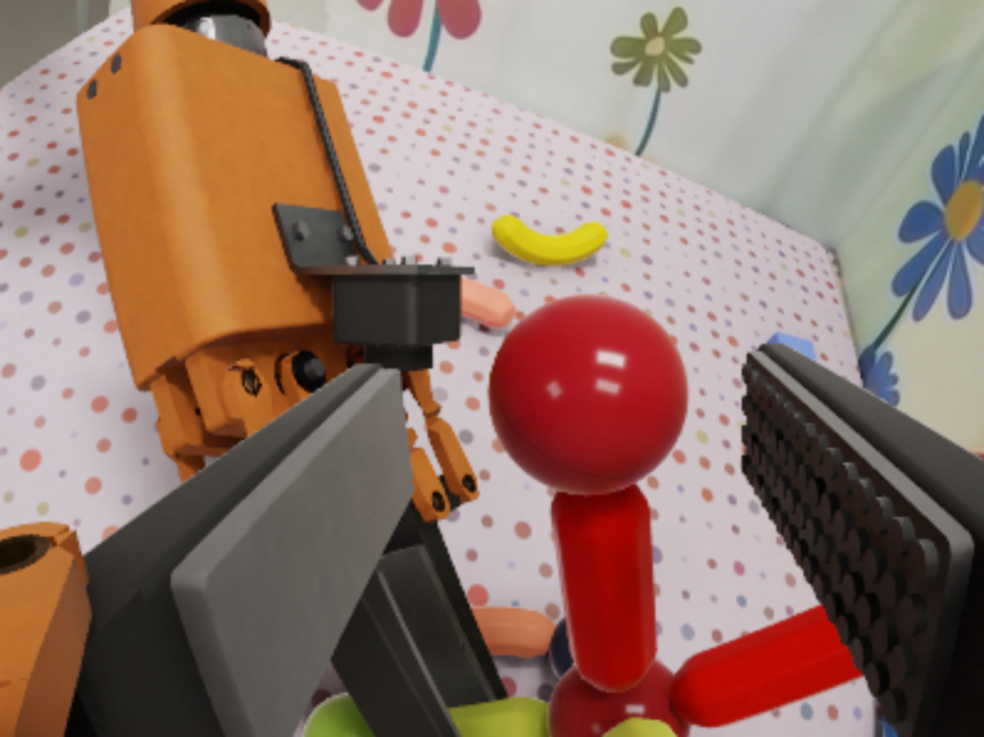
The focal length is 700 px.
[request] How much do the fingers need to go left or right to get in line with pixel (564,636)?
[reply] 0.4 centimeters to the left.
[request] In the gripper's frame of reference, is the yellow curved stick located at (572,253) up or down from the jaws' axis, and how much?
[reply] 0.2 centimeters up.
[request] What advance is still needed to bring the fingertips level with the yellow curved stick located at (572,253)?
[reply] About 30.6 centimeters.
[request] Need depth of pixel (564,636) from the camera.
[reply] About 23.1 centimeters.
